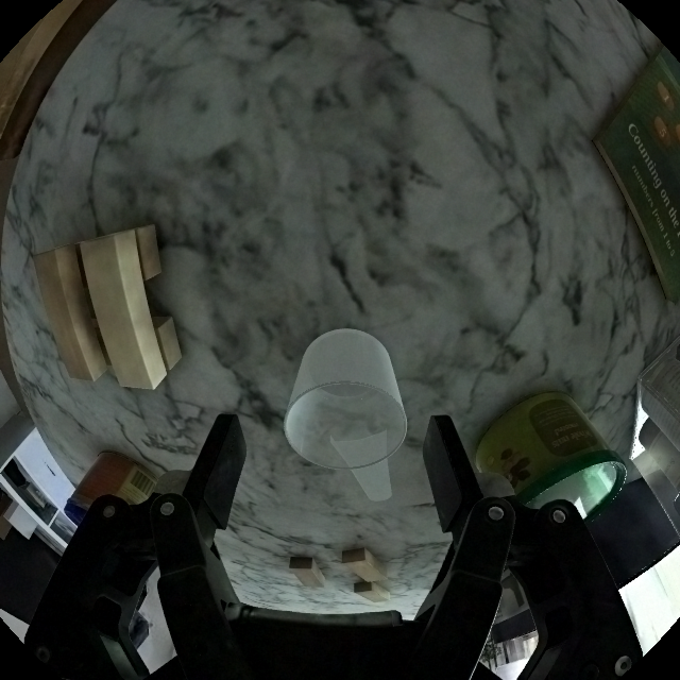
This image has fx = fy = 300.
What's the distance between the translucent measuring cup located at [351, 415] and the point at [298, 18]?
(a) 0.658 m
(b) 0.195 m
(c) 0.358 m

(b)

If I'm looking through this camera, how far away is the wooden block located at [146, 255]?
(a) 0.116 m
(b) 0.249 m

(a)

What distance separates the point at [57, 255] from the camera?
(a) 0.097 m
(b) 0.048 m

(a)

